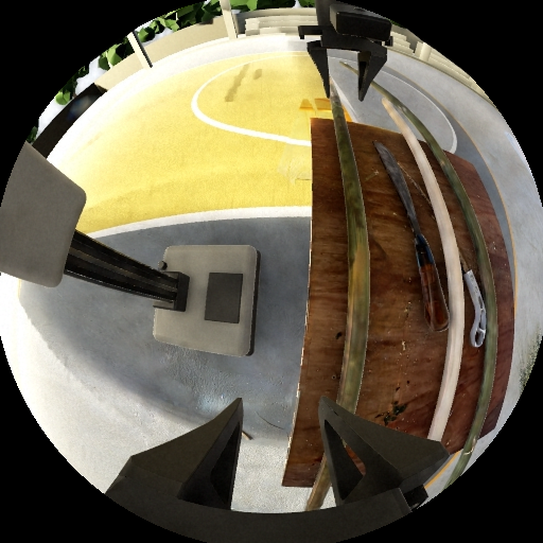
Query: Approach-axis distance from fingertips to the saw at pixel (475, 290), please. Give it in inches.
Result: 3.8 inches or so.
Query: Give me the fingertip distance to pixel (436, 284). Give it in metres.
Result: approx 0.238 metres
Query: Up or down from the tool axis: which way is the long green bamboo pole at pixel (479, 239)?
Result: Go up.
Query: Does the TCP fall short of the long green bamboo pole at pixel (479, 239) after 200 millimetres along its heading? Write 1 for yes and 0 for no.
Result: 0
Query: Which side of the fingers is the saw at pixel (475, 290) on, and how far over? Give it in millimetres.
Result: Approximately 329 millimetres right.
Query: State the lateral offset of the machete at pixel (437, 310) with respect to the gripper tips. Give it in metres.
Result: Approximately 0.206 metres right.
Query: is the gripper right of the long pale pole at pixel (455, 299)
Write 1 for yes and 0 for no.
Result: 0
